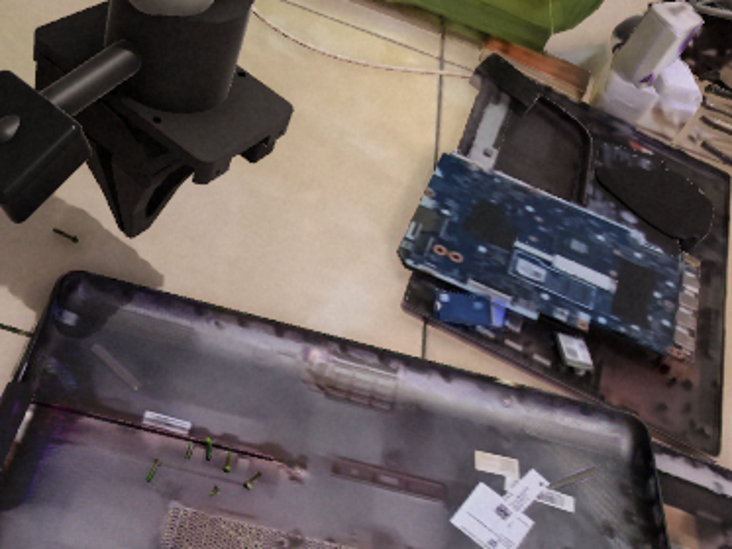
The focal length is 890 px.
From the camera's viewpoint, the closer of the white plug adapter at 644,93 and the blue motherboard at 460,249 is the blue motherboard.
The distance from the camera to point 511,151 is seventy centimetres.
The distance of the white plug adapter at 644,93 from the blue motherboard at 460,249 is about twenty-eight centimetres.
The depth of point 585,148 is seventy-two centimetres.
